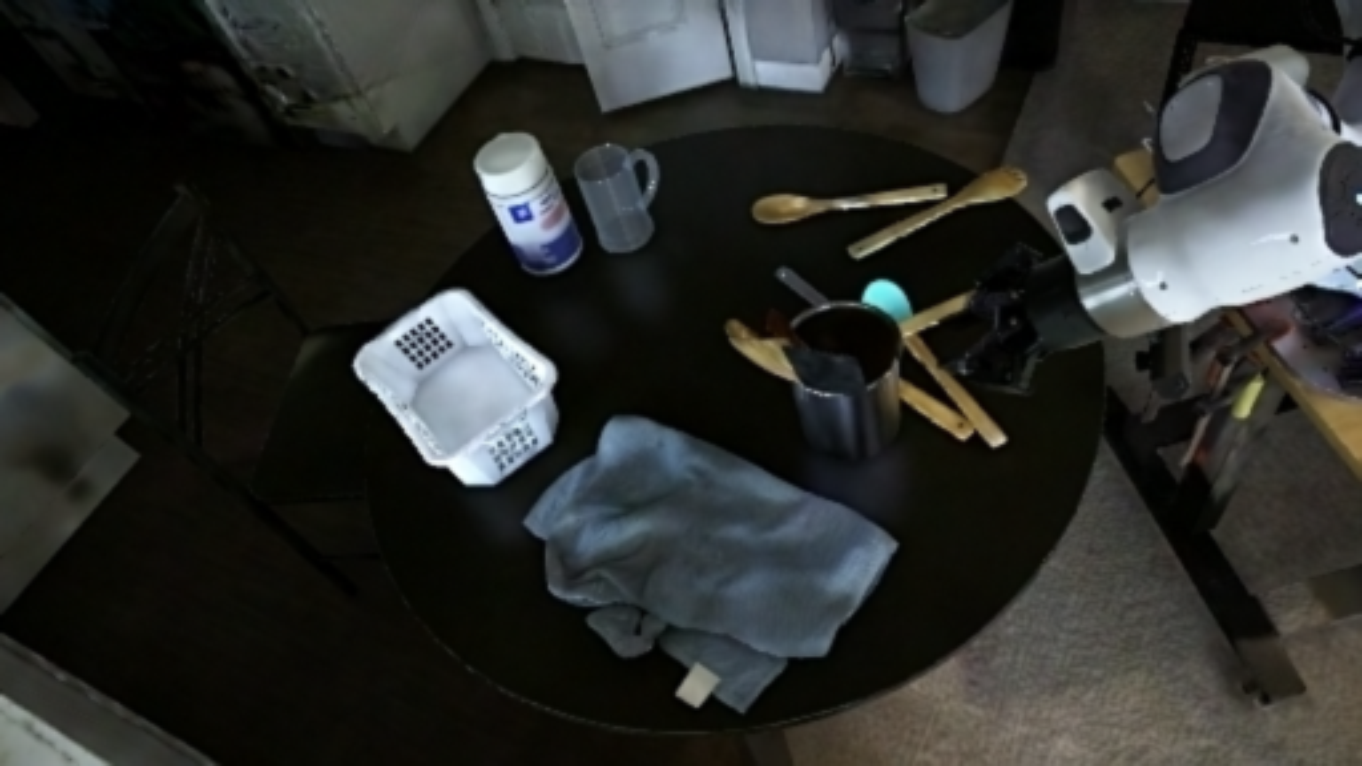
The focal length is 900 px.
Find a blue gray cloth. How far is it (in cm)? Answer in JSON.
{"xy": [669, 522], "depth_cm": 112.6}
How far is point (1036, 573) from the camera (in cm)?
101.7
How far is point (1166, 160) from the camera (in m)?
0.633
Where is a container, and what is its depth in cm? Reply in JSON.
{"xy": [948, 54], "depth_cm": 251.4}
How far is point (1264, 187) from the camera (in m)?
0.569
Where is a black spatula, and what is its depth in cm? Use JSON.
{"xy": [802, 363], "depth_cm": 95.2}
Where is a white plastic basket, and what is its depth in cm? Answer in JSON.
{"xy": [466, 416], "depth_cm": 133.8}
